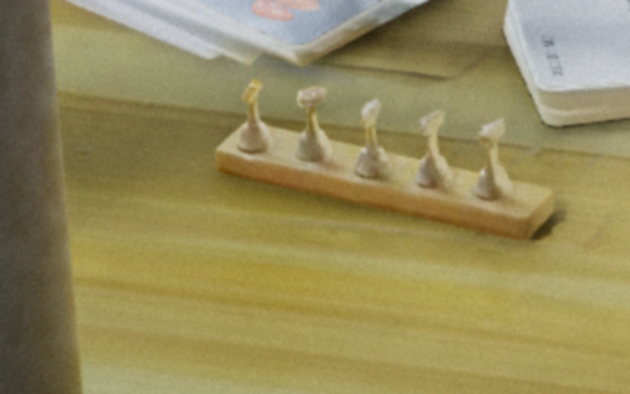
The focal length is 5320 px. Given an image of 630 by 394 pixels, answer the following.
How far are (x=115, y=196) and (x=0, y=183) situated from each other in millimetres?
593

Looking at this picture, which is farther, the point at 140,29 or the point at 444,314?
the point at 140,29

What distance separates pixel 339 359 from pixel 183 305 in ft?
0.197

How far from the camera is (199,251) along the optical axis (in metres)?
1.682

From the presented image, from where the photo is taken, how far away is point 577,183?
1708 millimetres

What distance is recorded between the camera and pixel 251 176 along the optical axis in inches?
67.61

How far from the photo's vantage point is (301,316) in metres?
1.645

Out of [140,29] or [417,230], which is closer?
[417,230]

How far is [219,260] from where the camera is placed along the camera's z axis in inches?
66.01

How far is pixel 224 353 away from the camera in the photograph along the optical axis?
1.628 metres

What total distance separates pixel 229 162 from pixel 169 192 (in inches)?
0.87

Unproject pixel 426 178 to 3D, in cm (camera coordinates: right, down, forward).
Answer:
(3.6, -0.6, 169.0)

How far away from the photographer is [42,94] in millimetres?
1136

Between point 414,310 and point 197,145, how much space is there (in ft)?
0.426

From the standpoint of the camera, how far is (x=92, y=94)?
5.825 feet

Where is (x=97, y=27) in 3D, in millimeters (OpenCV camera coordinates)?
(-74, -58, 1816)

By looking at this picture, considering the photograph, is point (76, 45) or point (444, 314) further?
point (76, 45)

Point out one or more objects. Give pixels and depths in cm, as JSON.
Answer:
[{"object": "wooden nail stand", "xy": [471, 212], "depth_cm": 168.0}, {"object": "nail holder", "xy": [253, 131], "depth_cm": 171.4}]
